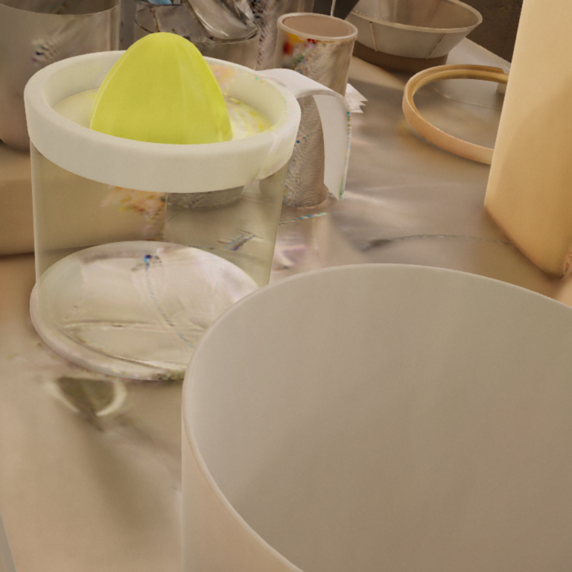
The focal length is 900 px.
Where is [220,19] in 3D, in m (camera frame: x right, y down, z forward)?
(-0.049, -0.200, 0.671)

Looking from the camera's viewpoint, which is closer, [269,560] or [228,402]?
[269,560]

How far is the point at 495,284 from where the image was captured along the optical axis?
0.30 m

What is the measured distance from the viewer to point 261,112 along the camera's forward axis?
554 millimetres

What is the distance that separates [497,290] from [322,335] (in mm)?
60

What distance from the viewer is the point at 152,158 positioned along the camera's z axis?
44.9 centimetres

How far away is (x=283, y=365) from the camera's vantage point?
29.7 cm

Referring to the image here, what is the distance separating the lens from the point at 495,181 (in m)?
0.75

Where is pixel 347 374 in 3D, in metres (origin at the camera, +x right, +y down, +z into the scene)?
(0.022, 0.031, 0.314)

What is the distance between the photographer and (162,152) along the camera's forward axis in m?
0.45

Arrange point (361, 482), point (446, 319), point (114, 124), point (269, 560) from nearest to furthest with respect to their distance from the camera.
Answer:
point (269, 560)
point (446, 319)
point (361, 482)
point (114, 124)

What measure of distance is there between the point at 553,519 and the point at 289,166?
454mm

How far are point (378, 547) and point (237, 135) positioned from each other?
0.26 meters

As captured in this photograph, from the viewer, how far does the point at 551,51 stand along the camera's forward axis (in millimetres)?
645

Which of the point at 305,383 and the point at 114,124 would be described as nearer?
the point at 305,383

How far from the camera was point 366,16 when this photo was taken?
102.5 centimetres

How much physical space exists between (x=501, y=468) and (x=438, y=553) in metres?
0.05
